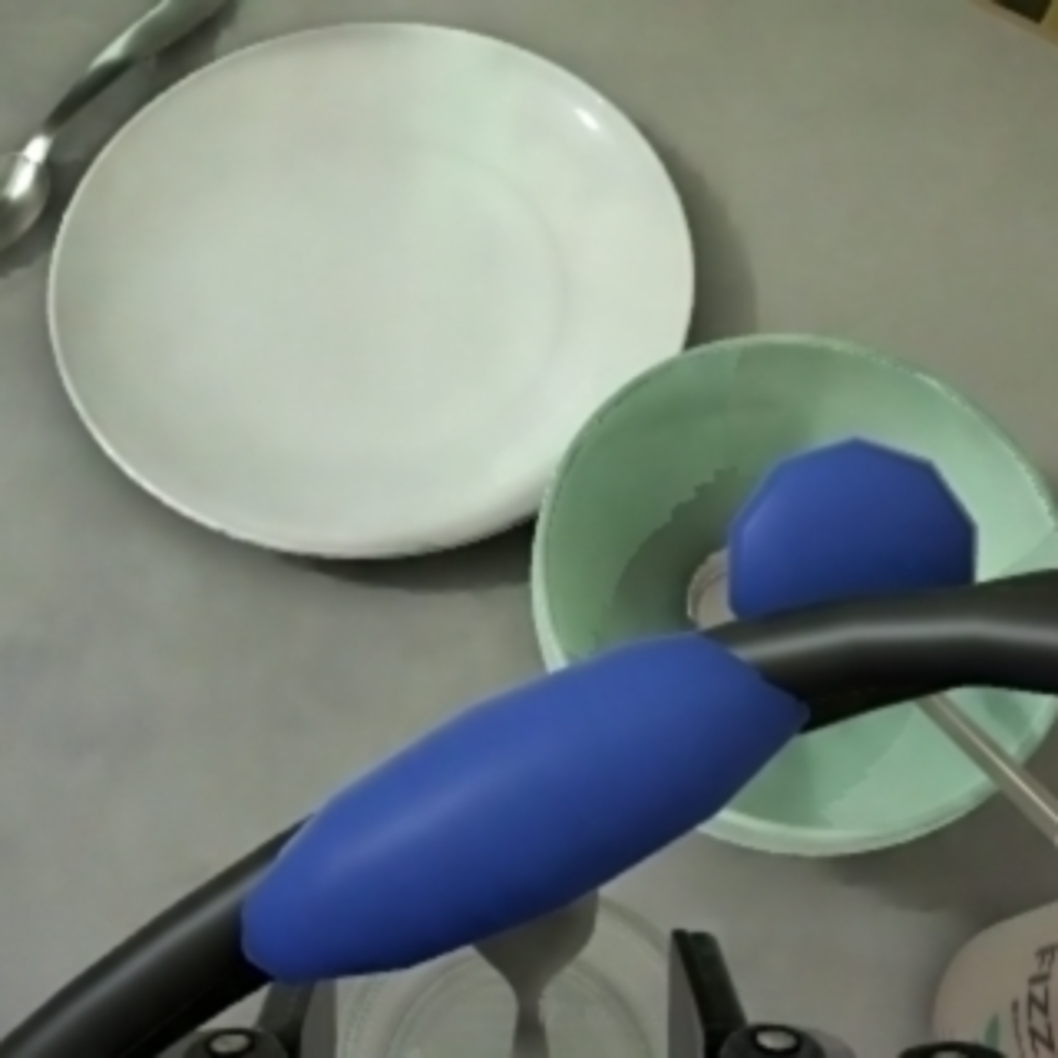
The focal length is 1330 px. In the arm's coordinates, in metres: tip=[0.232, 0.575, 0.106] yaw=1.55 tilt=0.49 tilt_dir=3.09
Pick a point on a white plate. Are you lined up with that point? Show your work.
White plate: at (355, 226)
Going straight down, the gripper lands at: (496, 1043)
Error right in the image ≈ -0.048 m
Error up in the image ≈ 0.261 m
Image right, in the arm's axes = (cos(yaw), sin(yaw)) = (cos(1.55), sin(1.55)) = (0.021, 1.000)
Image up, in the arm's axes = (-sin(yaw), cos(yaw)) = (-1.000, 0.021)
Move = error right · image right + error up · image up = -0.048 · (0.021, 1.000) + 0.261 · (-1.000, 0.021) = (-0.262, -0.043) m
Goal = tip + move = (0.232, 0.575) + (-0.262, -0.043) = (-0.030, 0.532) m
Length of the move = √((-0.262)² + (-0.043)²) = 0.266 m
Lined up (within 0.02 m)? 0.266 ≥ 0.02, so no
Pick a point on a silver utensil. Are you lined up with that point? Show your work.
Silver utensil: at (1036, 798)
Going straight down, the gripper lands at: (496, 1043)
Error right in the image ≈ 0.102 m
Error up in the image ≈ 0.039 m
Image right, in the arm's axes = (cos(yaw), sin(yaw)) = (cos(1.55), sin(1.55)) = (0.021, 1.000)
Image up, in the arm's axes = (-sin(yaw), cos(yaw)) = (-1.000, 0.021)
Move = error right · image right + error up · image up = 0.102 · (0.021, 1.000) + 0.039 · (-1.000, 0.021) = (-0.037, 0.103) m
Goal = tip + move = (0.232, 0.575) + (-0.037, 0.103) = (0.195, 0.678) m
Length of the move = √((-0.037)² + 0.103²) = 0.109 m
Lined up (within 0.02 m)? 0.109 ≥ 0.02, so no
